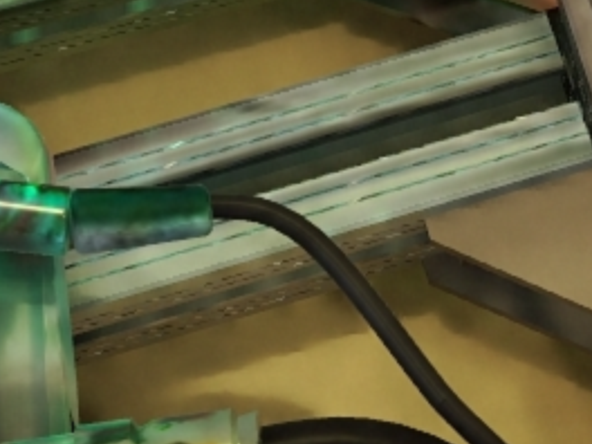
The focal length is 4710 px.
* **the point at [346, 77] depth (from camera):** 106.4 centimetres
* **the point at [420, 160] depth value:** 105.7 centimetres
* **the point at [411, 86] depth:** 106.3 centimetres
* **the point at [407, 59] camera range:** 106.5 centimetres
